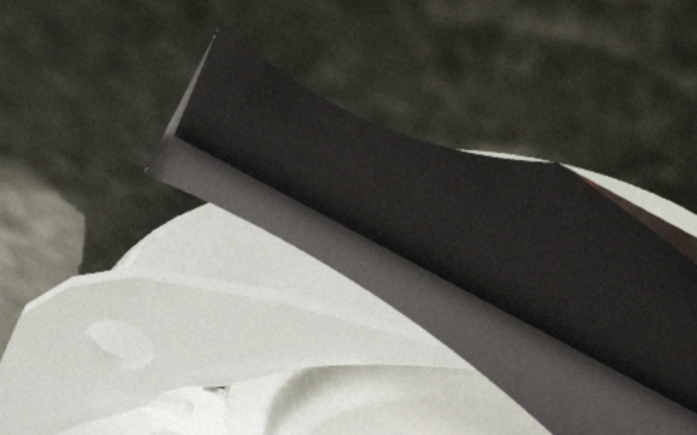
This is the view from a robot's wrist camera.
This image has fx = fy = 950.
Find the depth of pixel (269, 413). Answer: roughly 9.6 centimeters
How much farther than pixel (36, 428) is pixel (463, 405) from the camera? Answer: roughly 2.3 centimeters
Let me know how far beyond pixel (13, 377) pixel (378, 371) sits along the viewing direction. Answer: roughly 2.7 centimeters
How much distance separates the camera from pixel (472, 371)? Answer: roughly 8.5 centimeters
